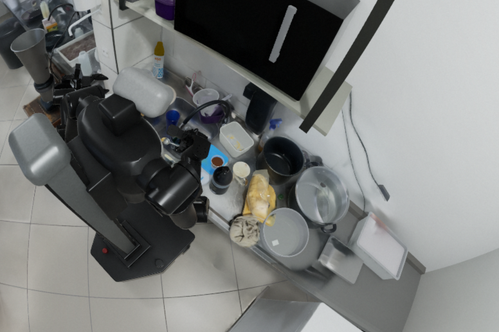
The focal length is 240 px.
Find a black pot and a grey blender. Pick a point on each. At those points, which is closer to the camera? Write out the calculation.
Black pot: at (274, 156), depth ≈ 133.8 cm
Grey blender: at (44, 92), depth ≈ 154.8 cm
Comparison: 133.8 < 154.8
Closer: black pot
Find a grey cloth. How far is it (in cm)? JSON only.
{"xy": [244, 230], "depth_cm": 104.7}
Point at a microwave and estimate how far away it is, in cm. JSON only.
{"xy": [276, 8], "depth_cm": 52.6}
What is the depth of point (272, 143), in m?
1.26
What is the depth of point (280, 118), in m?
1.16
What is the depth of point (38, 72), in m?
1.39
